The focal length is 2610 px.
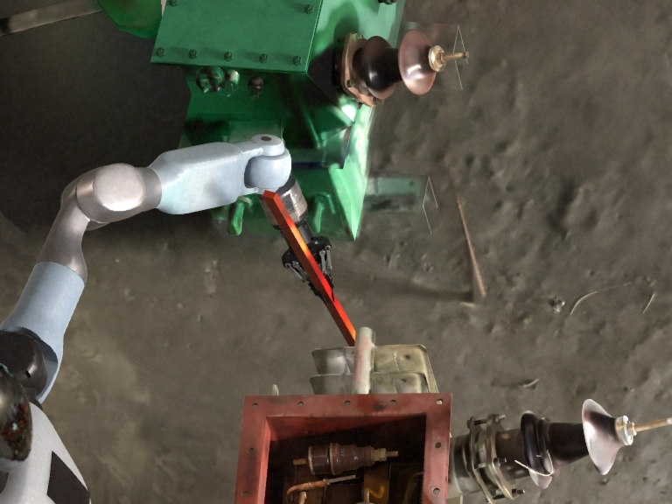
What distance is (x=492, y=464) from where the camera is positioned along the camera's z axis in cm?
420.2

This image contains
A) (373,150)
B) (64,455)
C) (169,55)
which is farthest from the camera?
(373,150)

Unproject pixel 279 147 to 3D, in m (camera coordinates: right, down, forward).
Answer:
(-0.098, -0.181, 4.524)

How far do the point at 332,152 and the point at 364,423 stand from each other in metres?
0.696

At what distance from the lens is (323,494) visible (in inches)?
170.69

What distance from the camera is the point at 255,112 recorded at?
4793mm

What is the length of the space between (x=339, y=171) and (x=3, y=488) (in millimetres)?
1287

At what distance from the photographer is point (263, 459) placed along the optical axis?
4296 mm

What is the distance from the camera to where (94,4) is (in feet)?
18.886

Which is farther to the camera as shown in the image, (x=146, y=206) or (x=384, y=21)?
(x=384, y=21)

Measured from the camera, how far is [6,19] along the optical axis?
5779 millimetres

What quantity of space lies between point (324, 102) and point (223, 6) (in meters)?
0.252

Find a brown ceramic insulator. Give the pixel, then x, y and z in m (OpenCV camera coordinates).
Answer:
(354, 454), at (0.031, 0.335, 4.319)

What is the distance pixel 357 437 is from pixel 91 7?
1737 mm

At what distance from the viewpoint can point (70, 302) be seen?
420.7cm

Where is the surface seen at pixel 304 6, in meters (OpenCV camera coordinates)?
(-0.055, -0.435, 4.628)

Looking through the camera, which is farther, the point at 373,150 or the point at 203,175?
the point at 373,150

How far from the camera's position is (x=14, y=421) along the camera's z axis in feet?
12.435
